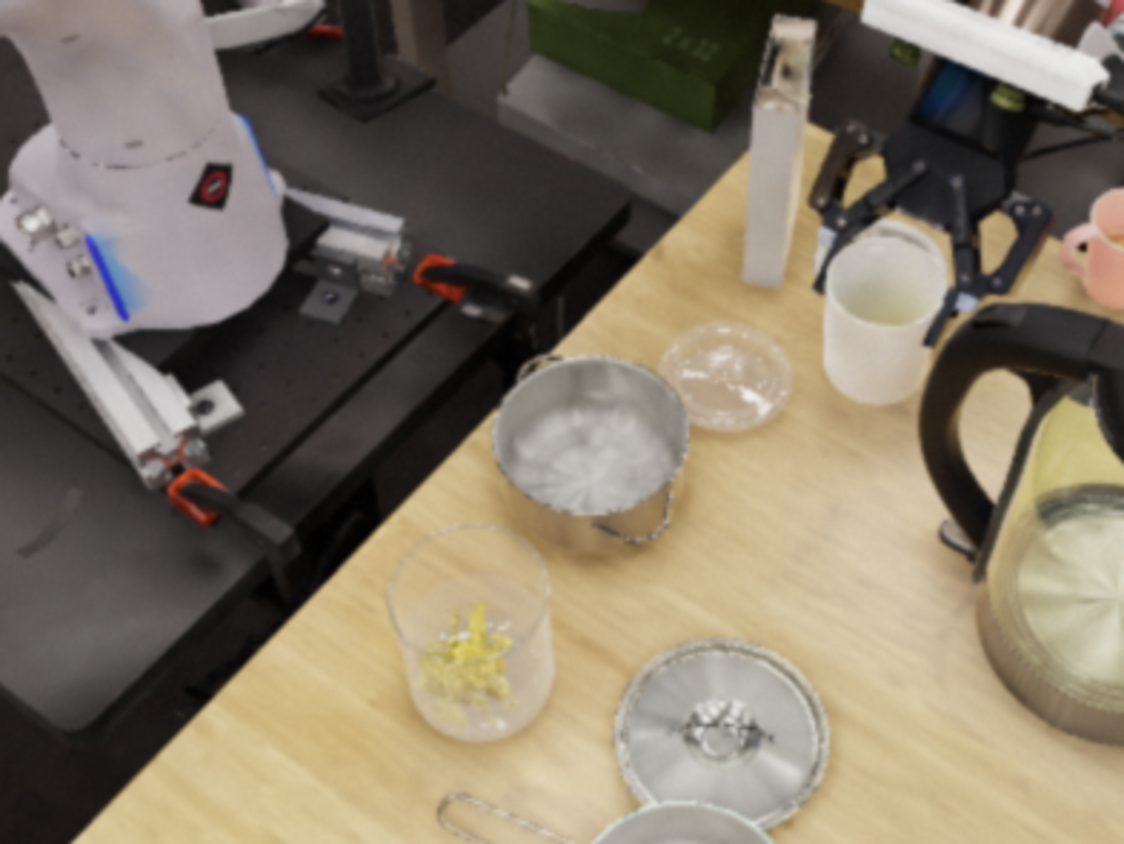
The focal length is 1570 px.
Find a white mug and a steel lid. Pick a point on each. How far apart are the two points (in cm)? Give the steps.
White mug: pixel (862, 364), depth ≈ 95.4 cm
Steel lid: pixel (679, 710), depth ≈ 89.4 cm
Gap in the image plane ≈ 22.6 cm
Depth gap = 95.4 − 89.4 = 6.0 cm
Total distance = √(gap in the image plane² + depth gap²) = √(22.6² + 6.0²) = 23.4 cm
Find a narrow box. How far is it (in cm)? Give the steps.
Location: (765, 236)
Opposite edges: (760, 285), (792, 17)
Size in pixels = √((792 − 760)² + (285 − 17)²) = 270 px
Actual size ≈ 18.7 cm
Distance from the camera = focal length × actual size ÷ size in pixels = 1570 × 18.7 ÷ 270 = 108.7 cm
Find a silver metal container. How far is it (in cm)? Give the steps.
Location: (562, 430)
Opposite edges: (590, 355), (590, 551)
Size in pixels = 551 − 355 = 196 px
Actual size ≈ 12.7 cm
Distance from the camera = focal length × actual size ÷ size in pixels = 1570 × 12.7 ÷ 196 = 101.7 cm
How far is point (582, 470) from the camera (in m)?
1.00
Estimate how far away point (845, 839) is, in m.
0.85
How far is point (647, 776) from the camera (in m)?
0.87
